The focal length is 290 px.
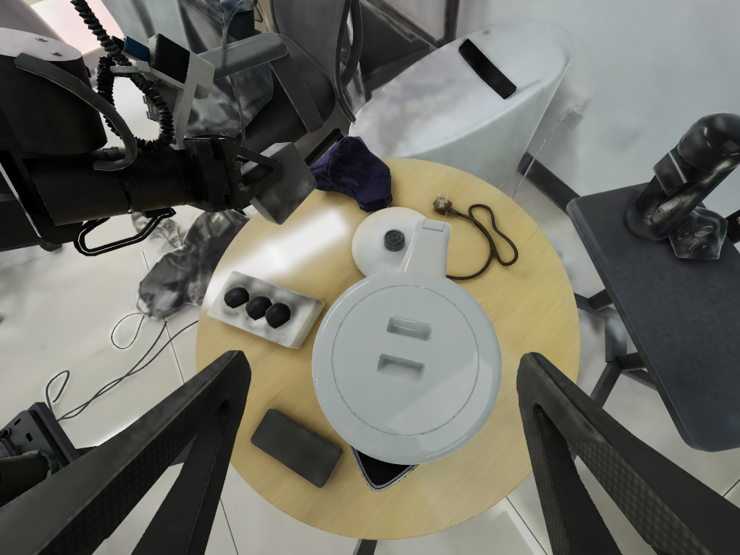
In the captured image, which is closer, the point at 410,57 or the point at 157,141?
the point at 157,141

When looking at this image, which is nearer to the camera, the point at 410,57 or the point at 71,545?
the point at 71,545

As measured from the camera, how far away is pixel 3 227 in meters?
0.219

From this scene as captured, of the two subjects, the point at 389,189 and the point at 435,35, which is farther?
the point at 435,35

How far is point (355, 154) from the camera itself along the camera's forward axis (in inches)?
21.40

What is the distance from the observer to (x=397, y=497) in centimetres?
36.8

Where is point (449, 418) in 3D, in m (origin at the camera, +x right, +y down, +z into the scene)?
(0.051, 0.088, 0.180)

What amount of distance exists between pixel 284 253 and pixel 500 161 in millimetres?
919

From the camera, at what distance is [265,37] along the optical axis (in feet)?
2.277

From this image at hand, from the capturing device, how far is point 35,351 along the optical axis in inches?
53.15

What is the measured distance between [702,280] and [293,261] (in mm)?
733

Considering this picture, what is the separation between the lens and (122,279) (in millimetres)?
1428

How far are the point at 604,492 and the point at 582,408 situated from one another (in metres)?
1.204

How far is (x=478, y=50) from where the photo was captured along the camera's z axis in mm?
963

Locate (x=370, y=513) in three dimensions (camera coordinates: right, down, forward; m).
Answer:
(0.003, 0.293, 0.366)

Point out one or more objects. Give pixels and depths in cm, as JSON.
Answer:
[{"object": "white electric kettle", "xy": [441, 389], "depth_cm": 18.7}, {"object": "dark blue cloth", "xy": [354, 171], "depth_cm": 54.3}, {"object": "black slim box", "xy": [293, 438], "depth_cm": 39.9}, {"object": "white rectangular block", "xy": [280, 322], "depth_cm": 44.2}]

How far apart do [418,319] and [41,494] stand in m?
0.178

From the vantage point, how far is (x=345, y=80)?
3.774 ft
